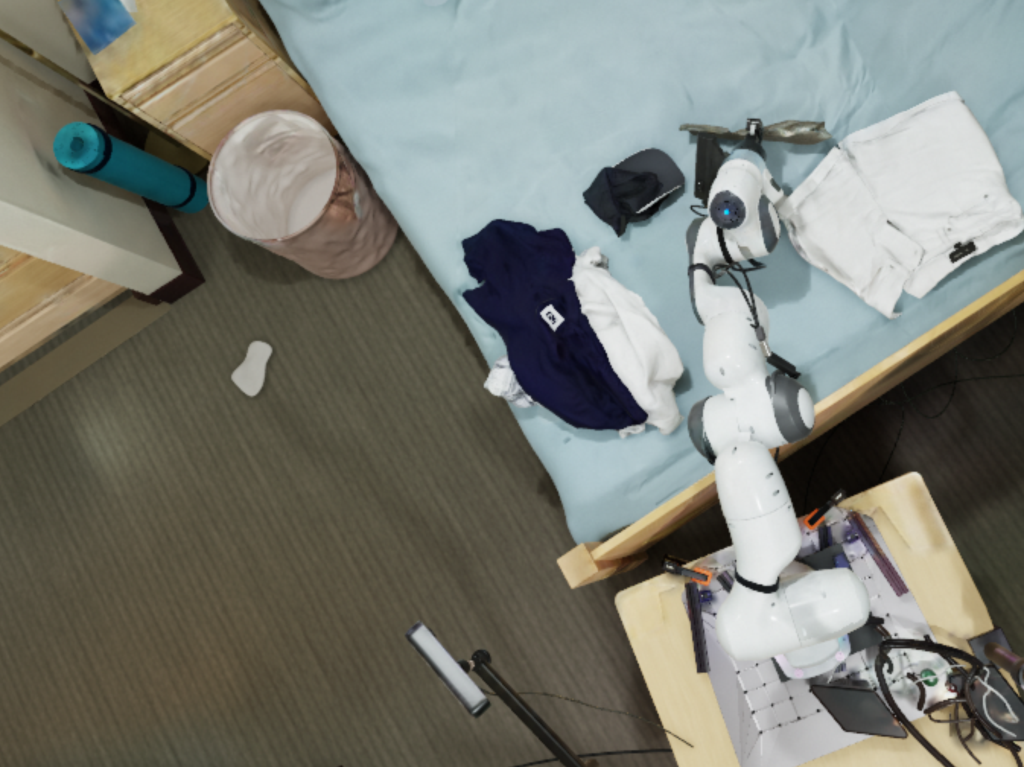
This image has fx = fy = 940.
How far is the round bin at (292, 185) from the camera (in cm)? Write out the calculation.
True size ≈ 57.1 cm
Endpoints: (216, 147), (395, 237)
Apparent size = sqrt((395 - 216)^2 + (237 - 147)^2) = 200 px
Depth = focal length * true size / apparent size = 940 * 57.1 / 200 = 268.4 cm
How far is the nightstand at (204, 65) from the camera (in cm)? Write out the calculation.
True size ≈ 34.6 cm
Endpoints: (140, 108), (248, 38)
Apparent size = sqrt((248 - 140)^2 + (108 - 38)^2) = 129 px
Depth = focal length * true size / apparent size = 940 * 34.6 / 129 = 252.1 cm
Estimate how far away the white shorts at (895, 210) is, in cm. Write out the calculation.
True size ≈ 44.6 cm
Endpoints: (814, 266), (991, 145)
Apparent size = sqrt((991 - 814)^2 + (266 - 145)^2) = 214 px
Depth = focal length * true size / apparent size = 940 * 44.6 / 214 = 195.9 cm
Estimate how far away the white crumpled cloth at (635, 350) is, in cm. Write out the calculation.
True size ≈ 34.4 cm
Endpoints: (612, 277), (662, 435)
Apparent size = sqrt((662 - 612)^2 + (435 - 277)^2) = 166 px
Depth = focal length * true size / apparent size = 940 * 34.4 / 166 = 194.8 cm
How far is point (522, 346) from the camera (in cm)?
196.3
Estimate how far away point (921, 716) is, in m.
1.847
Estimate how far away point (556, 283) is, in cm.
198.3
